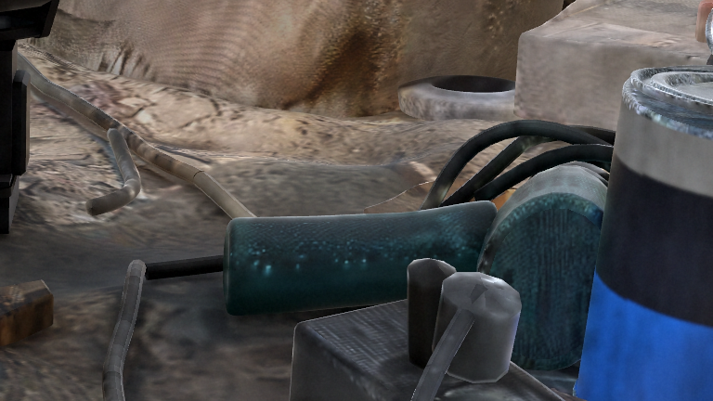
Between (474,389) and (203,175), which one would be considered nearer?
(474,389)

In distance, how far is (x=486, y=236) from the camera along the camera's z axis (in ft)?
2.299

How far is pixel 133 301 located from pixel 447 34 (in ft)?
1.463

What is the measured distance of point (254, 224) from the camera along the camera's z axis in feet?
2.300

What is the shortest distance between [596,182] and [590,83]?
252mm

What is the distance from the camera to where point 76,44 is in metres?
1.140

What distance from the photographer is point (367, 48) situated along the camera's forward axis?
1.058 m

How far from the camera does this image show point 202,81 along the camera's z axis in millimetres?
1070

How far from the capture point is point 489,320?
0.533m

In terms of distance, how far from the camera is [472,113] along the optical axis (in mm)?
1040

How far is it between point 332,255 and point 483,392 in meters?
0.144

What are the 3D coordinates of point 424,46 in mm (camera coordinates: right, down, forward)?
(40, -89, 1085)

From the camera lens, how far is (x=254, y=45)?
1057 millimetres

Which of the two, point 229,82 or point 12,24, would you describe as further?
point 229,82

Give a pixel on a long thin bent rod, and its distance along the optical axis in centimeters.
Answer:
(181, 172), 91.6 centimeters

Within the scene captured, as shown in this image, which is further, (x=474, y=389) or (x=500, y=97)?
(x=500, y=97)

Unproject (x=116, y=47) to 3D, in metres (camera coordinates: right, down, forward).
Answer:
(-0.142, -0.091, 1.107)

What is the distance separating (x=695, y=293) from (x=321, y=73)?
48.0 cm
